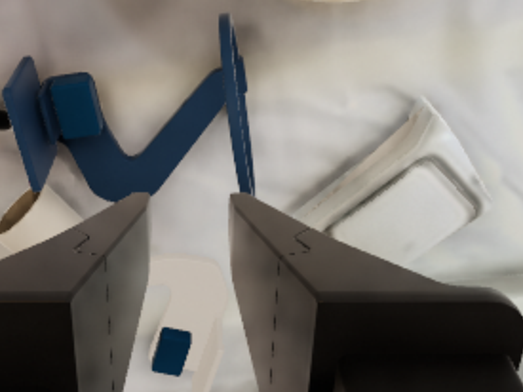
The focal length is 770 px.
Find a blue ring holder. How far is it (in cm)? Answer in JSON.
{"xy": [35, 126], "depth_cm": 26.0}
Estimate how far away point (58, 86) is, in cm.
26.0
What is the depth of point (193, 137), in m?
0.276
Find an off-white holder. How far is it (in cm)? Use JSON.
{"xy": [193, 294], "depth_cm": 31.2}
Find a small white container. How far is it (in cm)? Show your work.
Position in the image: (402, 206)
Edge pixels: (361, 160), (438, 243)
Span in the image = sqrt((438 - 361)^2 + (243 - 160)^2) = 113 px
Actual span: about 4.2 cm
Depth = focal length * actual span / span in the image = 770 * 4.2 / 113 = 28.6 cm
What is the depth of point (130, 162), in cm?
28.2
